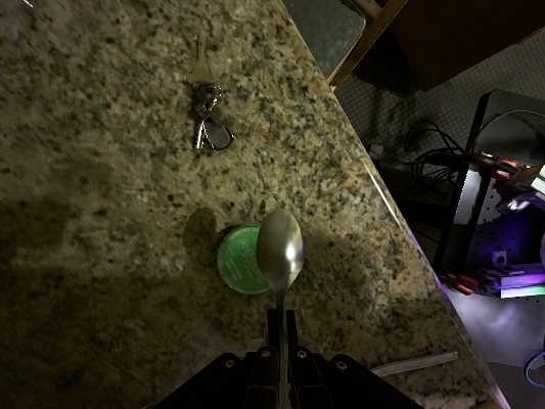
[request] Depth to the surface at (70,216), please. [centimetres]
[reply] 21.9 centimetres
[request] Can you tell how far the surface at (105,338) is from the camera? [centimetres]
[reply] 23.4 centimetres
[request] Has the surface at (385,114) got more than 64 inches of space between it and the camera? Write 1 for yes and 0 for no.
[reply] 0
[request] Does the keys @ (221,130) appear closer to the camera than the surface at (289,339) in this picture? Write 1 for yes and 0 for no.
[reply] 0
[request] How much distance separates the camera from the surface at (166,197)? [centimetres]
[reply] 22.2 centimetres
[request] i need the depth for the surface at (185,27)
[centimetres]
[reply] 20.7 centimetres
